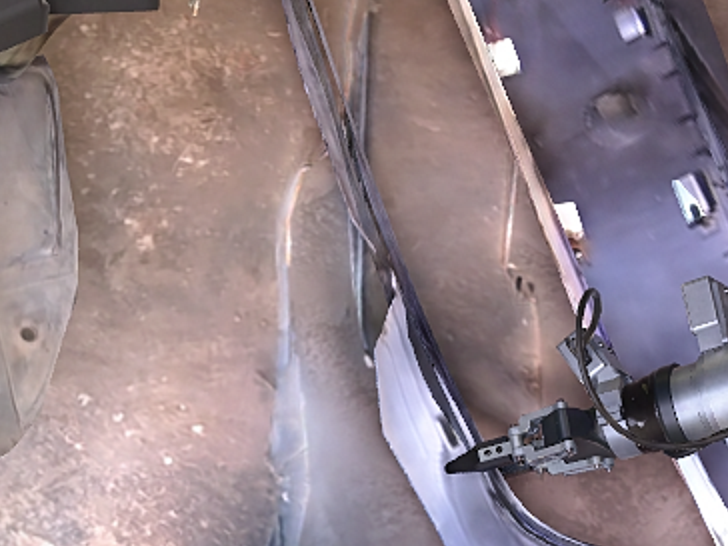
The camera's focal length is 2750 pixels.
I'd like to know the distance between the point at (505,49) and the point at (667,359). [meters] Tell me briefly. Estimated: 0.31 meters.
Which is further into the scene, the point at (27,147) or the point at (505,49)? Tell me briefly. The point at (505,49) lies farther out.
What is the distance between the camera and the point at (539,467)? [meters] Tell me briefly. About 2.16 meters.
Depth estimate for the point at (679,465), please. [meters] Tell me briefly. Looks like 2.20 meters.
